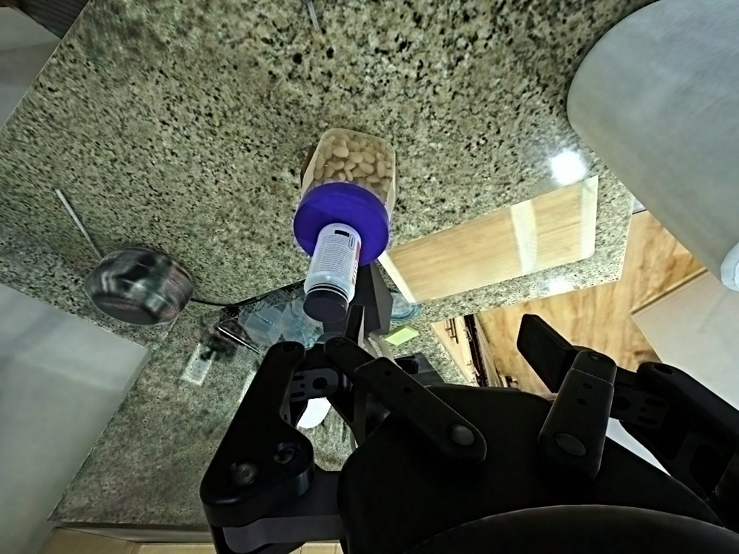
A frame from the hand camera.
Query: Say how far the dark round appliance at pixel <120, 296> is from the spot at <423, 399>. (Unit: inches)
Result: My estimate is 27.5 inches.
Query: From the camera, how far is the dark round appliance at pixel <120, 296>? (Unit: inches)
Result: That's 21.7 inches.
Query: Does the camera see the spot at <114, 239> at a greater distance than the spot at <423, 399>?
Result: Yep.
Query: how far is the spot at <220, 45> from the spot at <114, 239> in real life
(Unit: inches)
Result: Estimated: 19.7 inches.
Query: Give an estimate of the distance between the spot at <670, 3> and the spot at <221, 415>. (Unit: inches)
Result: Straight line: 47.0 inches.
